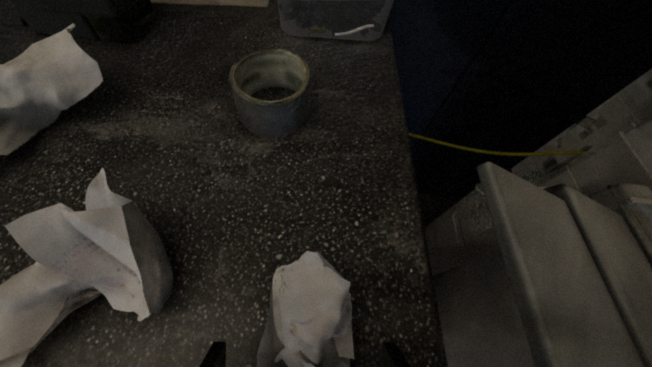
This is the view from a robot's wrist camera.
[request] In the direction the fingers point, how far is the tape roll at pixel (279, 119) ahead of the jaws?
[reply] ~81 millimetres
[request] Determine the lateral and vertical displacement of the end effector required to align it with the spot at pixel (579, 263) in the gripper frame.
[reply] 184 millimetres right, 44 millimetres up
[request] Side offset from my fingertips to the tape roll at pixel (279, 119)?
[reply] 21 millimetres left
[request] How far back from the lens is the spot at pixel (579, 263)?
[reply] ~170 millimetres
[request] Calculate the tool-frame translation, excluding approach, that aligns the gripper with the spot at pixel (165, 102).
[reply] 160 millimetres left, 195 millimetres up
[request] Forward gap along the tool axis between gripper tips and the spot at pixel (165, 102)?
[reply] ~128 millimetres
